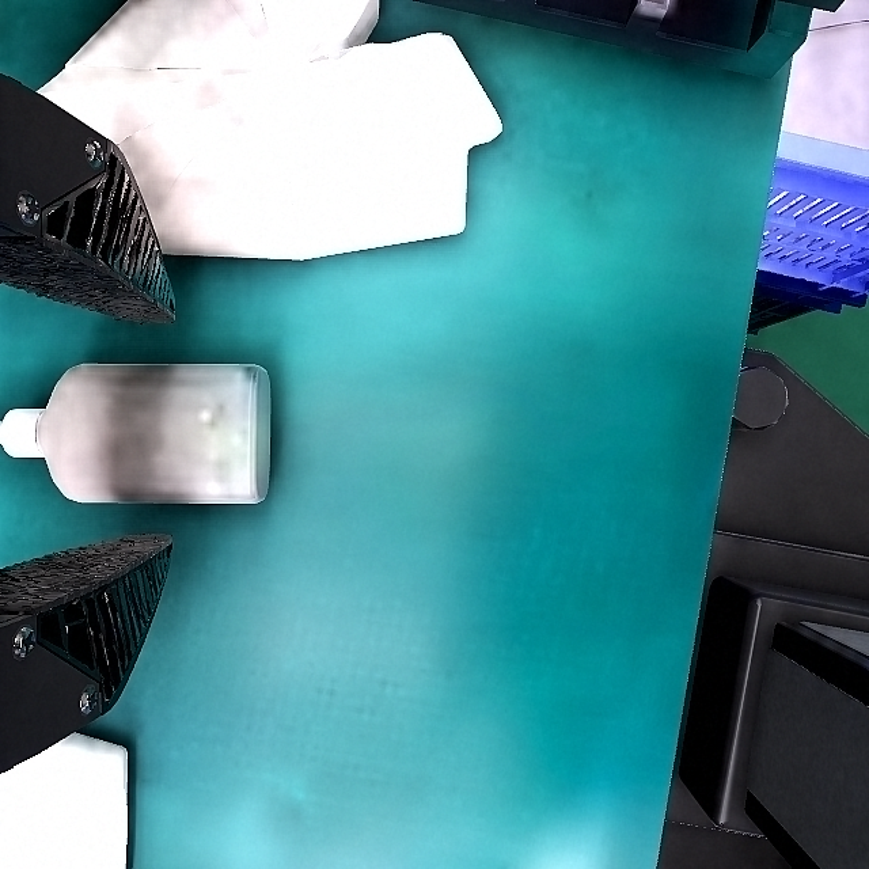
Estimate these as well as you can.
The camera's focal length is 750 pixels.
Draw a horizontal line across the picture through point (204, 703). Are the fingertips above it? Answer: Yes
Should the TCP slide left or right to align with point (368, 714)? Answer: Right
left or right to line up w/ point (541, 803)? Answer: Right
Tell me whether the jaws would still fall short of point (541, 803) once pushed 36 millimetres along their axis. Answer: No
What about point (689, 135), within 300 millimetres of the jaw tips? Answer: Yes
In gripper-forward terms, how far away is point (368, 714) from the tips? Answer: 1.2 centimetres
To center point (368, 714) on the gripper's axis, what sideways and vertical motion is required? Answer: Right: 5.3 centimetres / down: 7.8 centimetres
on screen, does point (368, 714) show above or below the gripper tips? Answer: Below
